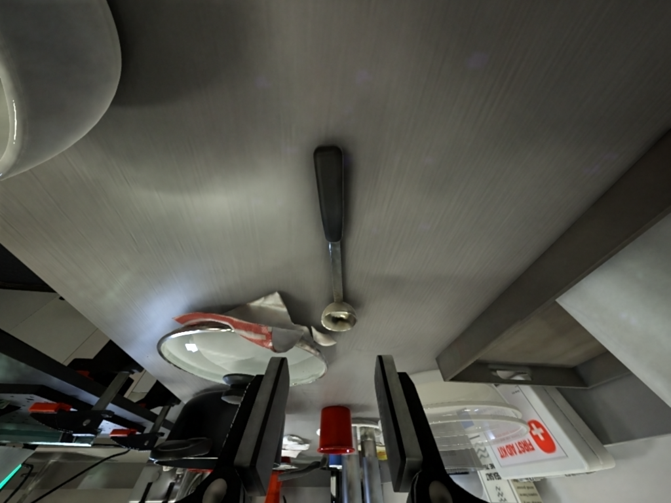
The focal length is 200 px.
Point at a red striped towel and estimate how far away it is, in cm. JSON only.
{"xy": [274, 335], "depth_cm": 22.1}
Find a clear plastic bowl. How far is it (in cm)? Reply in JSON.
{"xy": [490, 432], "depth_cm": 41.2}
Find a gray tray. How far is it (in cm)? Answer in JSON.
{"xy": [531, 327], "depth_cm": 27.2}
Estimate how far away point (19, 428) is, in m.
0.388
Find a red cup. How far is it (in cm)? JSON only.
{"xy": [339, 442], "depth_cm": 45.3}
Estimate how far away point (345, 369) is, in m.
0.371
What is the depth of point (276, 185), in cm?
15.2
